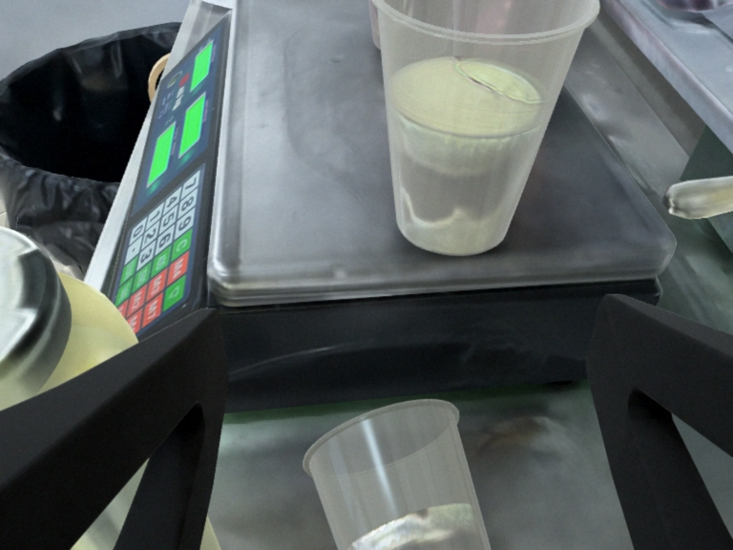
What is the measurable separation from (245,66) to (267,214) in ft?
0.509

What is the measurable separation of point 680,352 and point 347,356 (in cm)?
24.6

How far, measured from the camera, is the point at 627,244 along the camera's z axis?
0.910 feet

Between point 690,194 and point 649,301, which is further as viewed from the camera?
point 649,301

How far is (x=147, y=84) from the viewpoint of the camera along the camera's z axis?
45.32 inches

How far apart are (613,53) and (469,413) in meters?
0.529

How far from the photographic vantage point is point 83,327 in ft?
0.466

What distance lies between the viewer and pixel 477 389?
345 millimetres

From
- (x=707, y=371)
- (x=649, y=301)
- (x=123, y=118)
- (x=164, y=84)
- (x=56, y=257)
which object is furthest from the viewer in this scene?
(x=123, y=118)

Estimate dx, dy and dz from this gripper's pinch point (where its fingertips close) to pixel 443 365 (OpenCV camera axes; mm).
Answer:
(35, 39, 230)

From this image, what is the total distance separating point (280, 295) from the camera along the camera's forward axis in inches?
10.48

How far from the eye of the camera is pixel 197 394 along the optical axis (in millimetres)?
79

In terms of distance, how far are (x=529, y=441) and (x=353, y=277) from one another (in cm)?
15.2

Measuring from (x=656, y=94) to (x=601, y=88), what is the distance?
5.3 centimetres

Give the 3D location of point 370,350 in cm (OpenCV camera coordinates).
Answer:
(0.2, 3.9, 30.5)

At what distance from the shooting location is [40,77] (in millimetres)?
1036

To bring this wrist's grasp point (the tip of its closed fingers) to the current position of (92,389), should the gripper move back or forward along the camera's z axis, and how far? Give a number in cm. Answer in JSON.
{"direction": "back", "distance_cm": 3.6}

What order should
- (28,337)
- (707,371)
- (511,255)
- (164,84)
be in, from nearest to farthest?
(707,371), (28,337), (511,255), (164,84)

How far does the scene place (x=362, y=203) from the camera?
295 millimetres

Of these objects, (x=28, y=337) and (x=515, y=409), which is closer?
(x=28, y=337)

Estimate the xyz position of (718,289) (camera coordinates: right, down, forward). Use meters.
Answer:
(0.249, 0.010, 0.425)

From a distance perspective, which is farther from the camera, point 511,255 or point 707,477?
point 707,477

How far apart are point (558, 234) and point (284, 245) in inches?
5.04

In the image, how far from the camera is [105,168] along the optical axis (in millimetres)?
1206

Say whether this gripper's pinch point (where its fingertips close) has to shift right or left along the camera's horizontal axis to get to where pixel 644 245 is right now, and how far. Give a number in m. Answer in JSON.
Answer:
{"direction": "right", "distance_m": 0.123}

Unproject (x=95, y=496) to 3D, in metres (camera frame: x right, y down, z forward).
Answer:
(-0.024, 0.019, 0.052)

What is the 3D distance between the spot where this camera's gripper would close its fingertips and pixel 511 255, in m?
0.188
